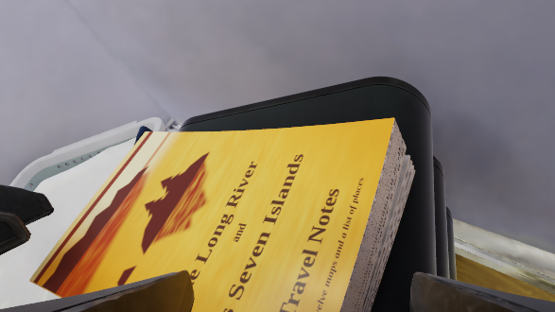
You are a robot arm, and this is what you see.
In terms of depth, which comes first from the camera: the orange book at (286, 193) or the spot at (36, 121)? orange book at (286, 193)
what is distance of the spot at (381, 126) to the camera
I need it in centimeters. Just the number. 14.2
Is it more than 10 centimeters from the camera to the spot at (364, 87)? Yes.
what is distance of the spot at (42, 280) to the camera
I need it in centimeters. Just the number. 19.9
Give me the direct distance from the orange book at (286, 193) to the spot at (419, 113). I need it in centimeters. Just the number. 10.4
